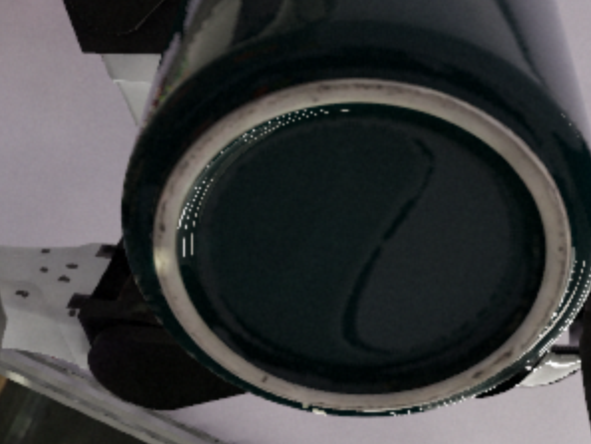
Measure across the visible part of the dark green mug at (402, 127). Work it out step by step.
Real span ≈ 7.6 cm
Endpoints: (123, 184), (582, 92)
Span in the image = √((582 - 123)² + (184 - 92)²) = 468 px
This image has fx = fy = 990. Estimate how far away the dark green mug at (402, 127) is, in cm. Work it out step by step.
Depth = focal length · real span / span in the image = 990 · 7.6 / 468 = 16.1 cm
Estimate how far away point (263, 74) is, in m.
0.149
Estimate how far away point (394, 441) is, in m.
1.091
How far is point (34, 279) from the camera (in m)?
0.580
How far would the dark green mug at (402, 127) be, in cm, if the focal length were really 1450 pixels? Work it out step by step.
Depth = focal length · real span / span in the image = 1450 · 7.6 / 468 = 23.5 cm
